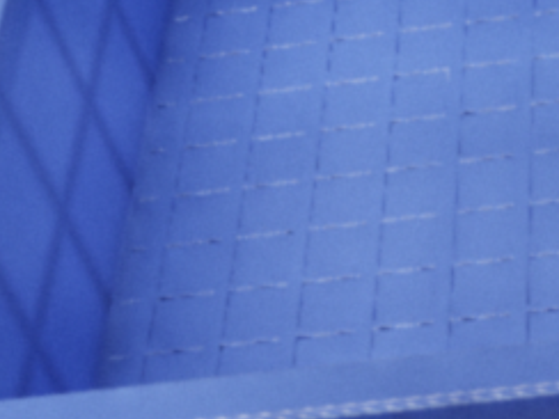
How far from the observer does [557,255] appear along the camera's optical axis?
79.9cm

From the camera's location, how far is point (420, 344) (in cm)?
78.5

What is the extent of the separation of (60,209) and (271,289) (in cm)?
7.4

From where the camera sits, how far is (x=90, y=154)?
83.8cm

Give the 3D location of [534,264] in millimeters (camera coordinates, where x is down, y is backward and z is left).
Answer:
(18, -799, -82)

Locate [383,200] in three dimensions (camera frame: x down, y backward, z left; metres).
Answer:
(-0.003, -0.838, -0.035)

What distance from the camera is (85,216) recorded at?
824 millimetres

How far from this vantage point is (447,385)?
0.621m

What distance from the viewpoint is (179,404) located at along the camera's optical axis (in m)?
0.640

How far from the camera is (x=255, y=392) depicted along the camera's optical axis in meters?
0.636

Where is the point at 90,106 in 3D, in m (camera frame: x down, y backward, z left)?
(-0.035, -0.846, 0.064)

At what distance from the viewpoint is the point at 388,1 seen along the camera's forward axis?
917 mm

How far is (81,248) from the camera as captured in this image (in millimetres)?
815

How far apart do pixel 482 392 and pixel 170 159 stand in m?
0.285

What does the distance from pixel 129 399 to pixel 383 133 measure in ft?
0.793

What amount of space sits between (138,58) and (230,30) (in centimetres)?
4.3
